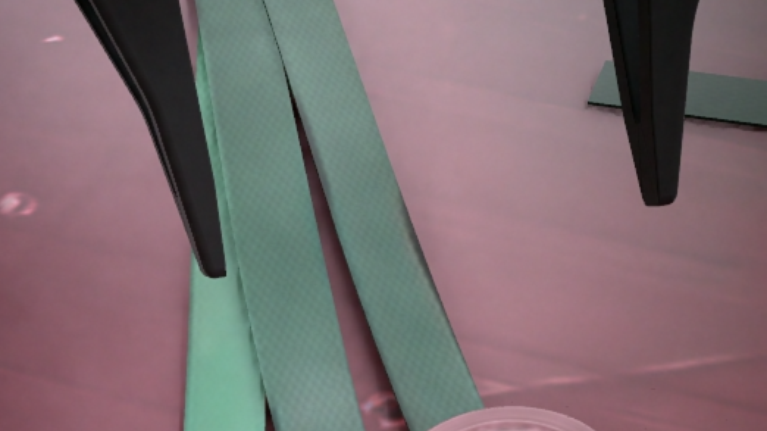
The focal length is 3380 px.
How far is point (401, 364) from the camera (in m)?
0.650
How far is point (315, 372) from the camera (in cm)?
65.1
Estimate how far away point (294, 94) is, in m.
0.721
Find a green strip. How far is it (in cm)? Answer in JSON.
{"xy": [274, 289], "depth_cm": 67.2}
